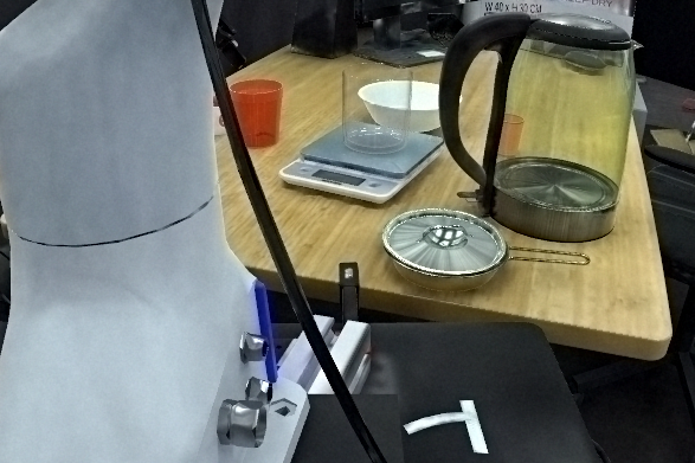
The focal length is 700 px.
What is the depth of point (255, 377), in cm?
37.9
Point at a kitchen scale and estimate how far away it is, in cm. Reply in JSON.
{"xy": [347, 169], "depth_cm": 83.9}
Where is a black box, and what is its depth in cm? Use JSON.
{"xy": [313, 23], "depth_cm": 138.9}
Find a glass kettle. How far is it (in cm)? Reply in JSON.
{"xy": [584, 145], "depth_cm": 67.7}
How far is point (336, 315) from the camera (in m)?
1.920
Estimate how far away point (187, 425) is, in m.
0.291
